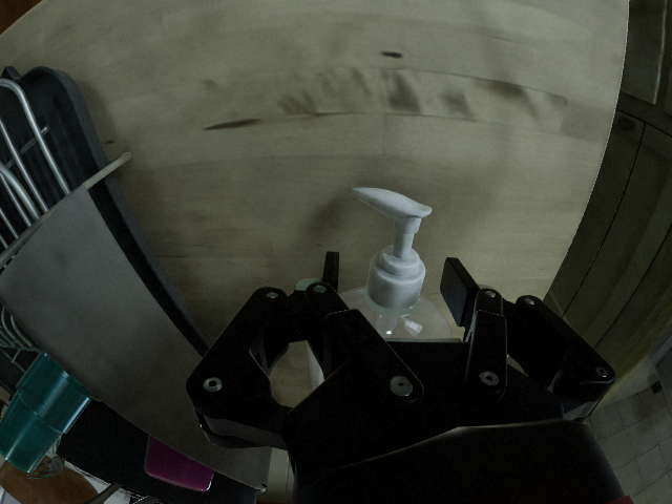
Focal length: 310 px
The depth of the spot at (470,418) is 6.6 cm.
The spot at (54,153) lies at roughly 12.6 cm from the camera.
In camera coordinates, the spot at (28,361) has a depth of 23.5 cm.
Given the spot at (67,245) and the spot at (286,433), the farther one from the lens is the spot at (67,245).
Measured point to point, the spot at (286,433) and the spot at (470,418) are 4.7 cm apart.
The vector from the spot at (28,361) to the spot at (398,350) has a length of 45.4 cm.
The spot at (398,350) is at a depth of 9.2 cm.
Measured point to point, the spot at (67,245) and the spot at (419,368) are 14.3 cm apart.
